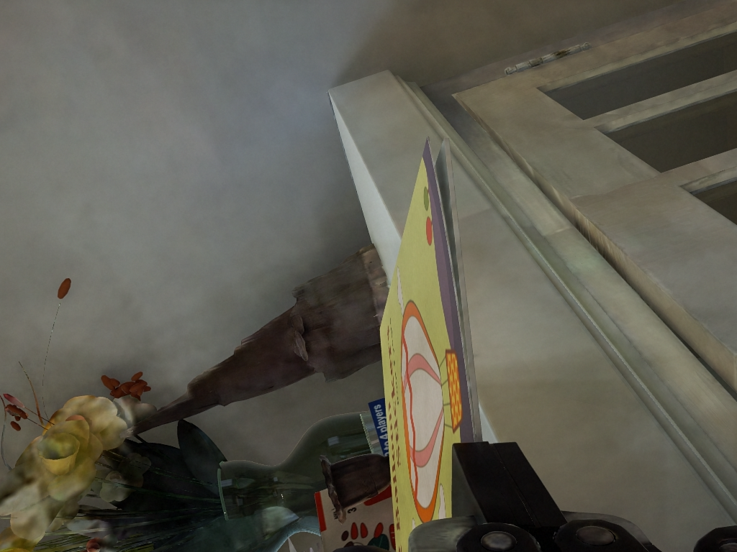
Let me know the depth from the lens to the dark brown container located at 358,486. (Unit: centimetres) approx. 48.3 centimeters
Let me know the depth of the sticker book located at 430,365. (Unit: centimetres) approx. 21.3 centimeters
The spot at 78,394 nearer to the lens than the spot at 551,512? nope
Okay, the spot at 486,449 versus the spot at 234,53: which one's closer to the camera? the spot at 486,449
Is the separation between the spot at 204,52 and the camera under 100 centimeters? yep
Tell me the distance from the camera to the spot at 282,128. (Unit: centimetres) approx. 82.4 centimeters
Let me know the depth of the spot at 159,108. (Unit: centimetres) approx. 79.3 centimeters
